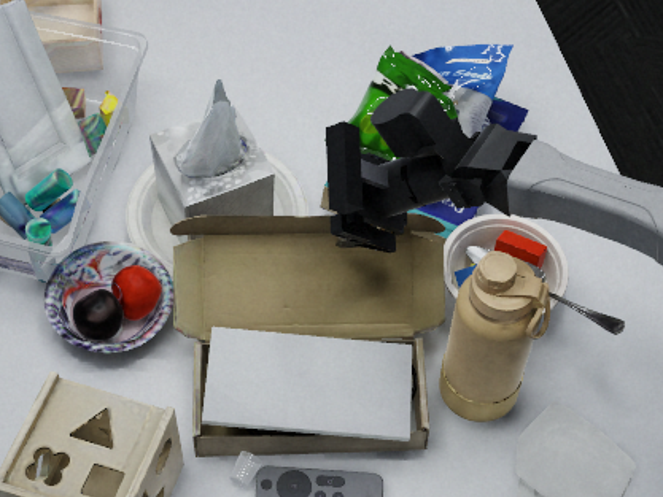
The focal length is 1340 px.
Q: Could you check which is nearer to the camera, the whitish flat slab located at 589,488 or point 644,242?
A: point 644,242
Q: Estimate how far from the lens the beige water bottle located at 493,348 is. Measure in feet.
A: 4.6
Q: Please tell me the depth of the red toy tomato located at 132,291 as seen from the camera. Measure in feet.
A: 5.1
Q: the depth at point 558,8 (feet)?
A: 9.8
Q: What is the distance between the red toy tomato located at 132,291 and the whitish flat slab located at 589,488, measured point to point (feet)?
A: 1.9
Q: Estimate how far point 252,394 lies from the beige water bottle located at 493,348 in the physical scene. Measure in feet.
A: 0.9
